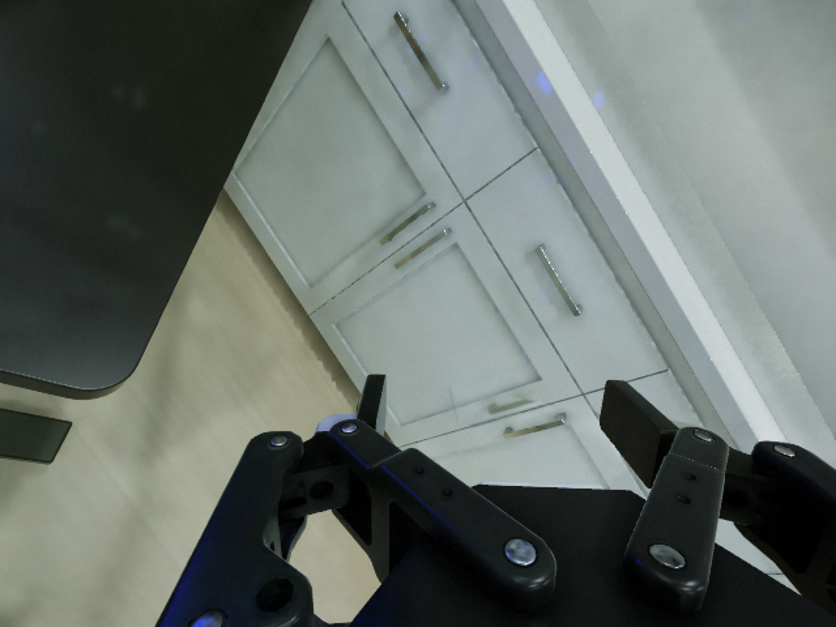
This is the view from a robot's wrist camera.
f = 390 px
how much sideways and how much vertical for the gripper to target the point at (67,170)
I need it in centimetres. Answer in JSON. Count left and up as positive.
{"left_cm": 24.1, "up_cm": 9.4}

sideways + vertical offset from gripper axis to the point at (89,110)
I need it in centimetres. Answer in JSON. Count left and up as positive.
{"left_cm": 24.8, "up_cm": 13.5}

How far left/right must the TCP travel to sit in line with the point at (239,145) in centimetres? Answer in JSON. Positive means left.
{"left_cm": 18.5}

